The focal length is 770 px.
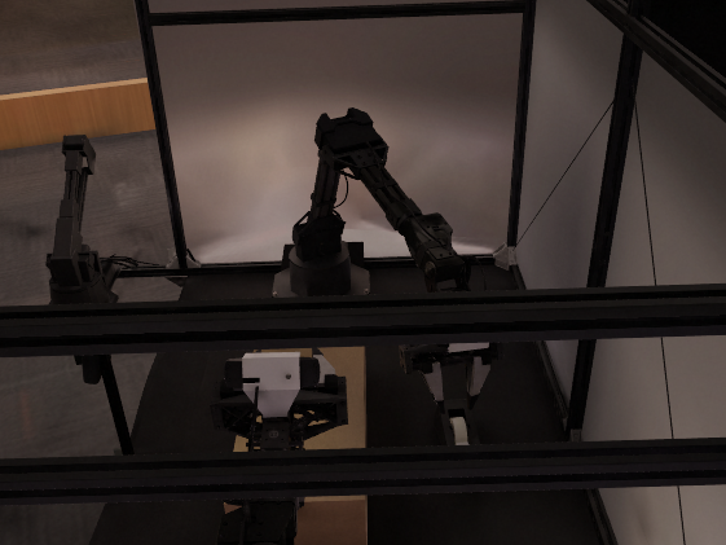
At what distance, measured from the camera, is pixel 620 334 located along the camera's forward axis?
0.397 m

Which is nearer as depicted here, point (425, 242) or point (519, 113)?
point (425, 242)

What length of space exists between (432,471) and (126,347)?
18.6 cm

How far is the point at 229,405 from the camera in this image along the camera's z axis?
0.831 meters

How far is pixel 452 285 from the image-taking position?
1.683 m

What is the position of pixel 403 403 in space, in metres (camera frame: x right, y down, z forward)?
(0.070, 0.230, 1.357)

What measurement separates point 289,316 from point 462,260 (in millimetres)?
751

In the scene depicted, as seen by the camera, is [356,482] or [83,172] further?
[83,172]

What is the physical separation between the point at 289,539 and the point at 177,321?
40.5 centimetres

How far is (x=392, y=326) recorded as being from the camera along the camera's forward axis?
1.312ft

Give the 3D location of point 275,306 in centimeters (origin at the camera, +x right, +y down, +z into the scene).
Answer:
(-4.6, 1.7, 40.1)

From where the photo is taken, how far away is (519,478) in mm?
456

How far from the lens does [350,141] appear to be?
1280 millimetres

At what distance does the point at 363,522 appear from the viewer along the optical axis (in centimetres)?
102.7

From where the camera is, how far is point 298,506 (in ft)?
2.461

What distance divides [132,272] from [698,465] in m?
1.486

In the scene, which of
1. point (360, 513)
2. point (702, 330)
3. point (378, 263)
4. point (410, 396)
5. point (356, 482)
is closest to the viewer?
point (702, 330)

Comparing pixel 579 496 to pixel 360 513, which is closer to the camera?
pixel 360 513

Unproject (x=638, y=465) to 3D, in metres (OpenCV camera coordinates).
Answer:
(0.159, 0.111, 0.445)

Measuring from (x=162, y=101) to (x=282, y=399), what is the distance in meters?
0.970

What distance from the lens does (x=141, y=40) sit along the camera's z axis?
148.0cm

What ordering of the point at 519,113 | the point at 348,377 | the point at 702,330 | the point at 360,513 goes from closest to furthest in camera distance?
the point at 702,330 < the point at 360,513 < the point at 348,377 < the point at 519,113
